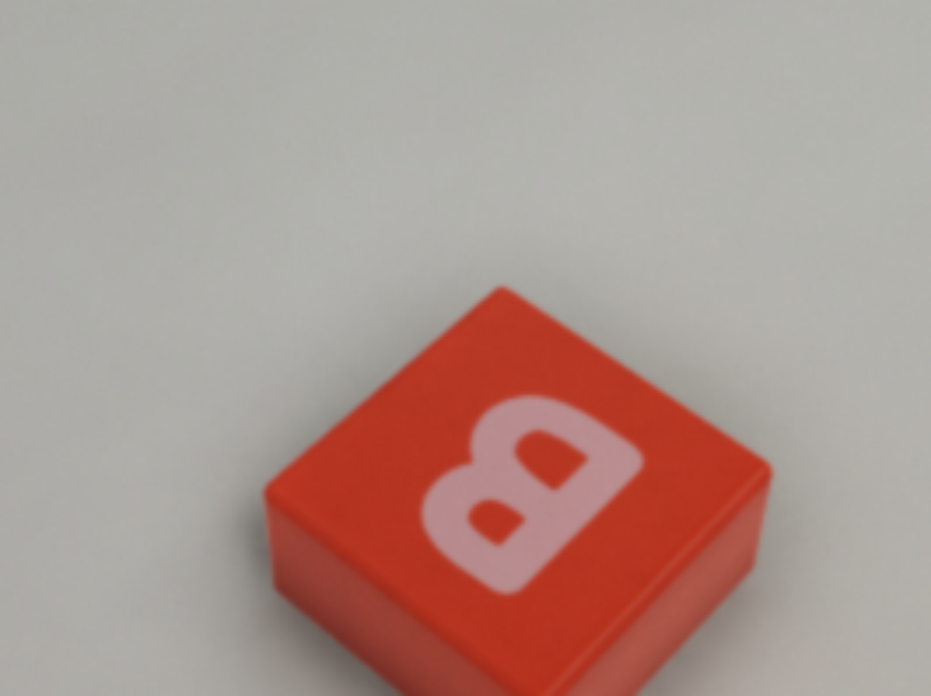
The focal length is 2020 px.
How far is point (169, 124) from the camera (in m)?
0.21
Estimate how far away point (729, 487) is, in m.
0.16
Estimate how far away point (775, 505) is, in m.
0.18
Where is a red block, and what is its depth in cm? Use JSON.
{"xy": [530, 617], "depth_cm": 15.2}
